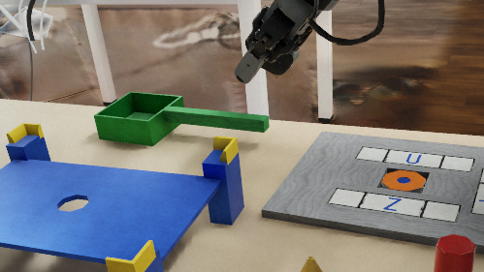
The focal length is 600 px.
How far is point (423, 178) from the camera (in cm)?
60.4
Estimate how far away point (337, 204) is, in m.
0.580
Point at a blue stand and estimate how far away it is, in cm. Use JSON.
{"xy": [27, 209], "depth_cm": 54.8}
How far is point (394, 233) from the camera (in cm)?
53.4
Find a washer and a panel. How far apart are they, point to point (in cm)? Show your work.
Washer: pixel (388, 184), depth ≈ 60.1 cm
Panel: pixel (316, 168), depth ≈ 64.3 cm
Offset in the image plane ≈ 6.8 cm
Depth offset = 64.3 - 60.1 = 4.2 cm
Distance = √(offset in the image plane² + depth offset²) = √(6.8² + 4.2²) = 8.0 cm
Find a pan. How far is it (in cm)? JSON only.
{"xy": [146, 122], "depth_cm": 73.8}
